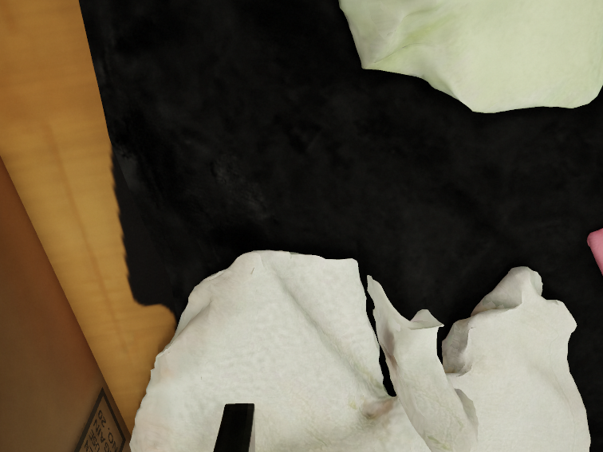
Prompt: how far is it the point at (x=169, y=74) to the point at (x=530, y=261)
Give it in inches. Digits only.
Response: 8

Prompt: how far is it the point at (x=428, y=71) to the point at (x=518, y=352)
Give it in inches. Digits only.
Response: 6

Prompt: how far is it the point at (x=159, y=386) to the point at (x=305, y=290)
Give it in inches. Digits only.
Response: 4

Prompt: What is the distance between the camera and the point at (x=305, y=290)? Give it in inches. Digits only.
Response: 13

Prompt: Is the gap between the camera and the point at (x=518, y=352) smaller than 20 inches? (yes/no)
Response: Yes

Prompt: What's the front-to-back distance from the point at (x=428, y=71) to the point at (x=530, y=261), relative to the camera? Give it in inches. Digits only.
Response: 2

